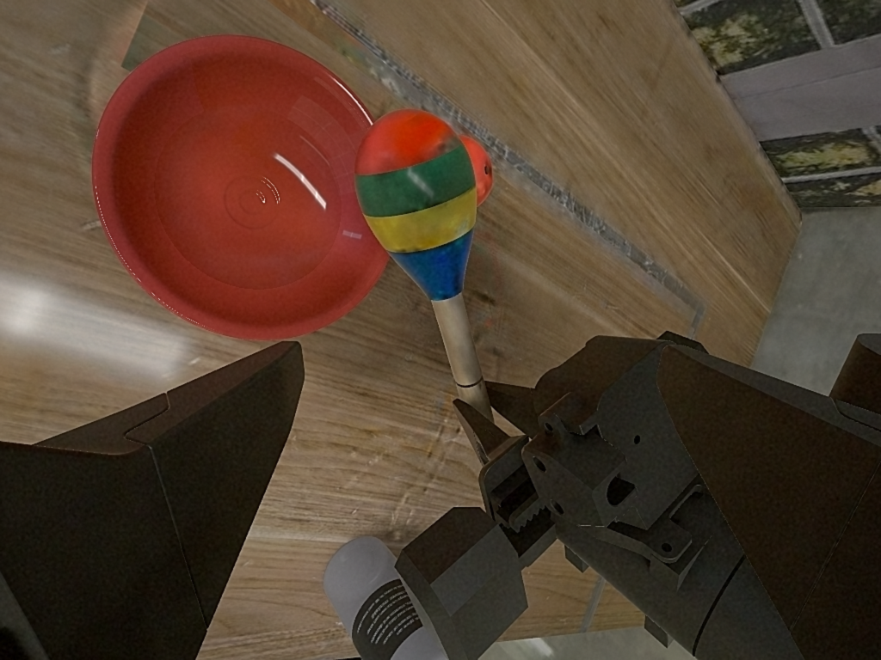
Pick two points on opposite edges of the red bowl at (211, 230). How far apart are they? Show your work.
True size ≈ 16.0 cm
Edges: (219, 34), (255, 340)
Size in pixels = √((255 − 219)² + (340 − 34)²) = 308 px
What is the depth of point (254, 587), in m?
0.359
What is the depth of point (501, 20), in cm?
39.0
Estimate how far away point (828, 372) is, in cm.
72.1
